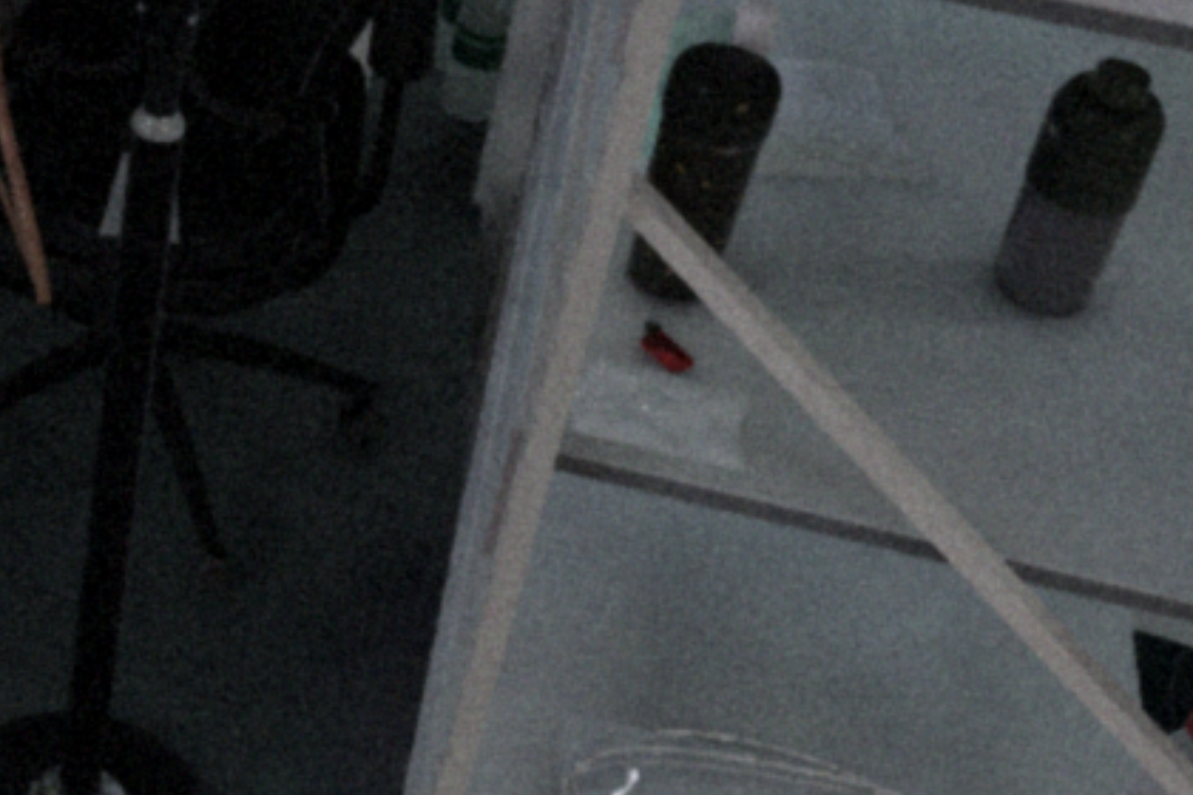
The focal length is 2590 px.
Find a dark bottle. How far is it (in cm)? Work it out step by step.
Location: (1086, 134)
Endpoints: (1029, 312), (1129, 62)
Apparent size = √((1129 − 1029)² + (312 − 62)²) = 269 px
Physical size ≈ 21.2 cm
Depth = focal length × physical size ÷ apparent size = 2590 × 21.2 ÷ 269 = 204.1 cm
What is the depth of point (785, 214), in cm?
208.7
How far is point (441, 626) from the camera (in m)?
2.876
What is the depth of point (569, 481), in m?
2.445
